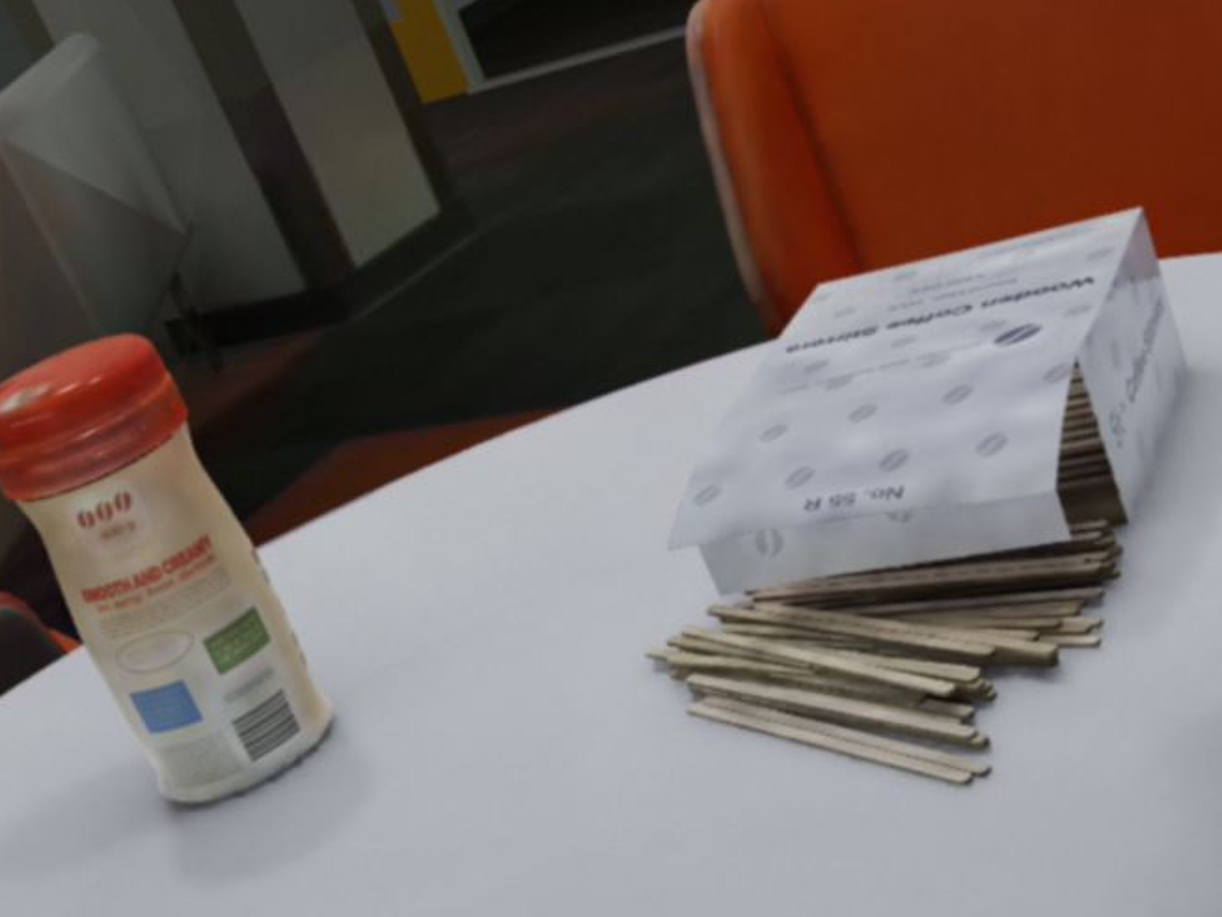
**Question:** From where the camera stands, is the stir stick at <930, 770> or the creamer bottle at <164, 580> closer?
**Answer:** the stir stick

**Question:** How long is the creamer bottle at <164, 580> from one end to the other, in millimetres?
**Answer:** around 135 millimeters

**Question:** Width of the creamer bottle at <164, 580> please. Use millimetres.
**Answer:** around 73 millimeters

